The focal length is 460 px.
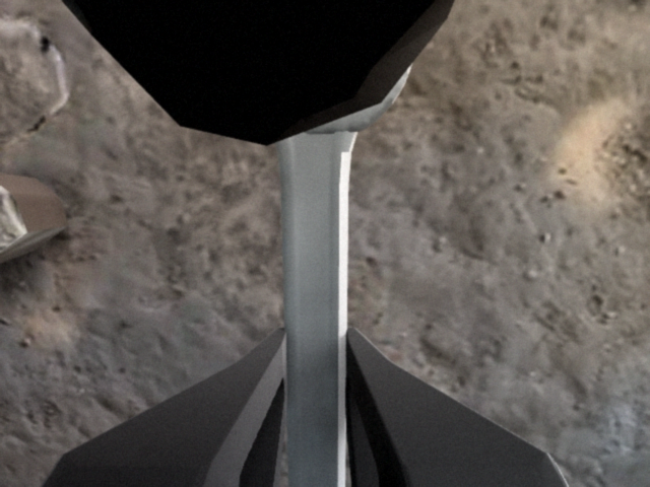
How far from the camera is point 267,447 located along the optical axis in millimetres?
106

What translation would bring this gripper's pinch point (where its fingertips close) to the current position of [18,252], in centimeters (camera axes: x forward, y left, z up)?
(4.9, 11.8, 2.6)

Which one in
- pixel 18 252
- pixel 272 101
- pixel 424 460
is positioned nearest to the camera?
pixel 272 101

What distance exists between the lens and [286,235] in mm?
116

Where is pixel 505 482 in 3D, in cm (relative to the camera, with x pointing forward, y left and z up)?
(5.0, -2.0, -2.6)

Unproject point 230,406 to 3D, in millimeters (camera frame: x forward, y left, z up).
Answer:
(70, 15, -25)

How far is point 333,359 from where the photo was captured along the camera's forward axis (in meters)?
0.120

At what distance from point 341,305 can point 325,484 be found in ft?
0.174

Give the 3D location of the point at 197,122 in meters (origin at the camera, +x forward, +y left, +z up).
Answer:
(0.020, 0.005, 0.005)

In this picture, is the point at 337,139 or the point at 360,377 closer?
the point at 360,377

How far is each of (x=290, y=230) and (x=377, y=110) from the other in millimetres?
36

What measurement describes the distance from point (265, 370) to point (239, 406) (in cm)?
1.8

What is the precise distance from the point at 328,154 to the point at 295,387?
0.062 meters

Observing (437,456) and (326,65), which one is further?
(437,456)

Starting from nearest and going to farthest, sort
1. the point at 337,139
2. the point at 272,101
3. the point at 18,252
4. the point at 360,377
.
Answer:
the point at 272,101, the point at 360,377, the point at 337,139, the point at 18,252

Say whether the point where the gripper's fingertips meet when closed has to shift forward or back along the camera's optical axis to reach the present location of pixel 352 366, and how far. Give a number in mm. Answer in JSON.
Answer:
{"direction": "back", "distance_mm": 30}

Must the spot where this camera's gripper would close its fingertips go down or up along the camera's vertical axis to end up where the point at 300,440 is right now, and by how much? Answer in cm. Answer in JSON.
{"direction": "down", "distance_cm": 2.5}

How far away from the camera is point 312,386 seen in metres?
0.123

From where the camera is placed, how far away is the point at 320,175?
11.2 cm

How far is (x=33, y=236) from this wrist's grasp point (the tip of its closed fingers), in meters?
0.119

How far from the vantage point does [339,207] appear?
11.2cm

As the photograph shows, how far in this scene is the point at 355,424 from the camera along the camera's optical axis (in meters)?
0.110

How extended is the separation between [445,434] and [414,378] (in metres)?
0.022

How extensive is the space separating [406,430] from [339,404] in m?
0.064

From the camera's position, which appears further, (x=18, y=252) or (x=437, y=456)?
(x=18, y=252)

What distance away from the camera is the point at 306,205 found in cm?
11.4

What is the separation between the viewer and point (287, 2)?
2.2 cm
